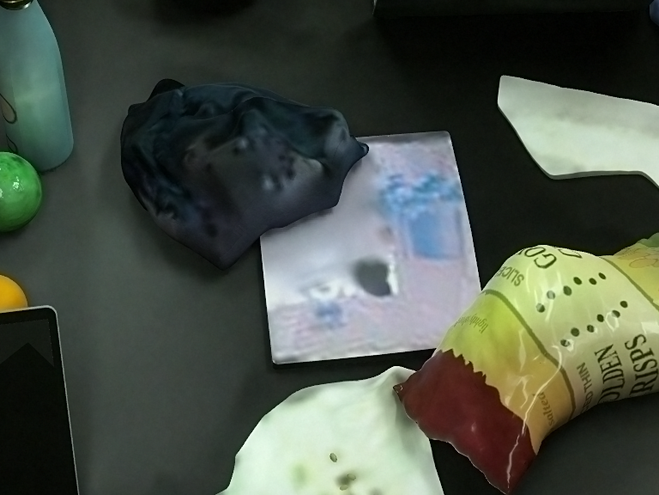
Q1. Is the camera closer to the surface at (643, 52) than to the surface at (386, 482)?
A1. no

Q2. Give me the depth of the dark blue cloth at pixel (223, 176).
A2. ~1.94m

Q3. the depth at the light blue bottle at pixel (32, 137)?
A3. ~2.02m

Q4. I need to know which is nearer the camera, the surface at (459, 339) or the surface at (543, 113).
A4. the surface at (459, 339)

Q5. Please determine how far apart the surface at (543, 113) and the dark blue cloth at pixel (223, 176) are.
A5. ~0.38m

